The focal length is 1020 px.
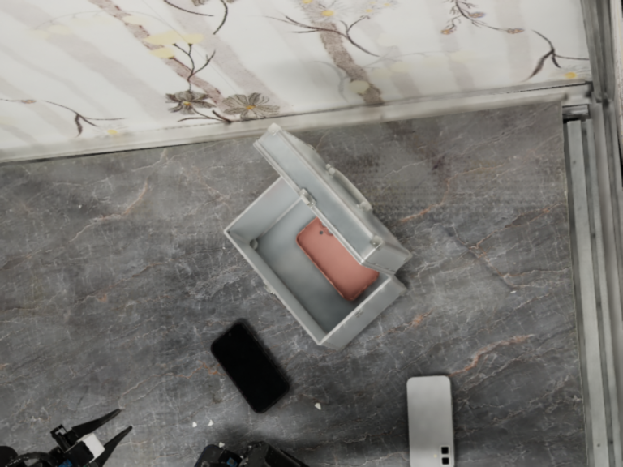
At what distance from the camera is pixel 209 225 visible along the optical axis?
180.1 cm

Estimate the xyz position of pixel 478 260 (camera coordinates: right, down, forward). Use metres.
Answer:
(0.269, 0.044, 1.644)

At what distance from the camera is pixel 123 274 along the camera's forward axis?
183.2 centimetres

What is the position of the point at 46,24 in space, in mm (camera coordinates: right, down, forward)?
(-386, -304, 1483)

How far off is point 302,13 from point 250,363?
597 millimetres

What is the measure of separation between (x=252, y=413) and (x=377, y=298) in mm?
304

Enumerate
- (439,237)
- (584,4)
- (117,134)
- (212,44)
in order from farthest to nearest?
(117,134), (439,237), (212,44), (584,4)

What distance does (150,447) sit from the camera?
5.733ft

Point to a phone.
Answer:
[425, 390]

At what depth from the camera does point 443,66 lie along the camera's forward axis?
1.648m

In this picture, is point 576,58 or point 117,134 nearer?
point 576,58

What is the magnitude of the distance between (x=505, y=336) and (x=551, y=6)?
510mm

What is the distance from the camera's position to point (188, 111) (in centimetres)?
182.0

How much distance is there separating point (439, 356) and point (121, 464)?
22.99 inches

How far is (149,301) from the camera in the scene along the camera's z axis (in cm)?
180.5

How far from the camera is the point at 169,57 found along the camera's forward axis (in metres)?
1.611

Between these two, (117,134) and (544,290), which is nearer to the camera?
(544,290)

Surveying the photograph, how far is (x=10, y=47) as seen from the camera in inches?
61.20

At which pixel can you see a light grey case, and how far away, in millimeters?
(277,246), 1748 millimeters
